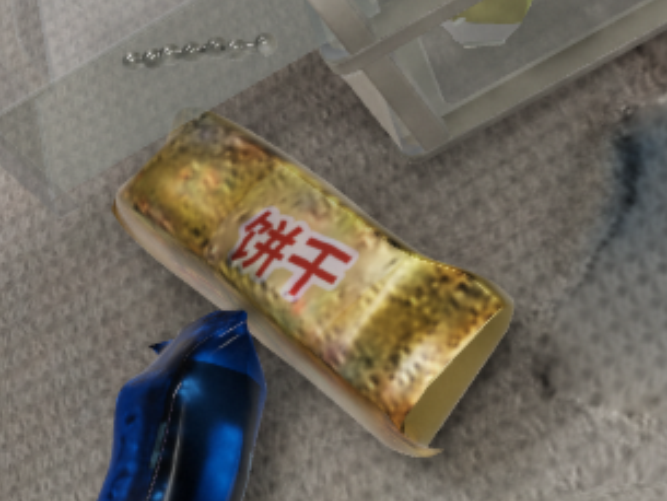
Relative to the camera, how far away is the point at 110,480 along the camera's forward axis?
622 millimetres

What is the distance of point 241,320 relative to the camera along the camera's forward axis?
24.99 inches

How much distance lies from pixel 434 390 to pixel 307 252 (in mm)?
70

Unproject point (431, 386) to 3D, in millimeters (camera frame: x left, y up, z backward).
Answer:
(-32, -44, -578)

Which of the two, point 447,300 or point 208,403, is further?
point 208,403

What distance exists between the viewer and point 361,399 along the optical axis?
58.3cm

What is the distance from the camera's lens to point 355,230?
0.609 metres

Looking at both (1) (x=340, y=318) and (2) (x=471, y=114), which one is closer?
(1) (x=340, y=318)

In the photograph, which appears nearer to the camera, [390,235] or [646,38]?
[390,235]

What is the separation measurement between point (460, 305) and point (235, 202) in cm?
10.6

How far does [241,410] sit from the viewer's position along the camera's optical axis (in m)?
0.630

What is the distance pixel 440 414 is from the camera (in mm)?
590

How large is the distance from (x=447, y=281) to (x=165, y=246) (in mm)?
132

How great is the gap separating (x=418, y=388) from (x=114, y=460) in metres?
0.122

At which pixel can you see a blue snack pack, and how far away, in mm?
(191, 405), 620 mm

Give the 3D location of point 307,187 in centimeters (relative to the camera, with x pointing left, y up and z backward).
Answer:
(0.9, 2.3, -63.1)

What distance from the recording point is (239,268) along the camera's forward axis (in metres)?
0.629

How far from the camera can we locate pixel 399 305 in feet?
1.923
